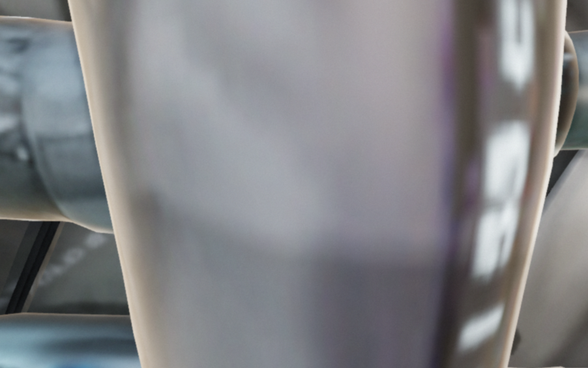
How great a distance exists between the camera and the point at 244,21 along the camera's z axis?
0.036m

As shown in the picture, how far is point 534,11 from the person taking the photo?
0.041m

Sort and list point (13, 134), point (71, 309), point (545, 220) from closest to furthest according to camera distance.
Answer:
point (13, 134), point (545, 220), point (71, 309)

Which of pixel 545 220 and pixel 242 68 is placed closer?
pixel 242 68

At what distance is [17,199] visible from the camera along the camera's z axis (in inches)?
4.52

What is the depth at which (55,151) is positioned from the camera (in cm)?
10.6

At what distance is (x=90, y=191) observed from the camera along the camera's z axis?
0.357 feet

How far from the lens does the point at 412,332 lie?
0.146 feet

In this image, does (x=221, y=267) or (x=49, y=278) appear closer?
(x=221, y=267)

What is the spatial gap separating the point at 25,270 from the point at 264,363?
16.4 centimetres

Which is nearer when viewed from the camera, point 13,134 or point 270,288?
point 270,288

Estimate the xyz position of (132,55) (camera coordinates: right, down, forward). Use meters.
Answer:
(-0.014, -0.011, 0.041)

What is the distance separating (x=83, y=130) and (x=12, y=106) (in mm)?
18

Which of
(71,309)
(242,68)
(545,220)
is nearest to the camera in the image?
(242,68)

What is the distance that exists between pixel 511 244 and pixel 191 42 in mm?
37

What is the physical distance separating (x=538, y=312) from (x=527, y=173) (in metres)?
0.137

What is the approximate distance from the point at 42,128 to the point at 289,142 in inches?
3.48

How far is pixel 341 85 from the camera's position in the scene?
37 mm

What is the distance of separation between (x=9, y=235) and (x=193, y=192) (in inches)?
5.99

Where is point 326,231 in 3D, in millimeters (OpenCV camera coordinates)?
(3, 4, 40)

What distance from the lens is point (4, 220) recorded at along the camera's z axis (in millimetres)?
162

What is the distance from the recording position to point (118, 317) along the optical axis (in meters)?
0.153

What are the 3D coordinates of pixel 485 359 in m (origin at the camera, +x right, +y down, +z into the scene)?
(0.022, 0.020, 0.052)
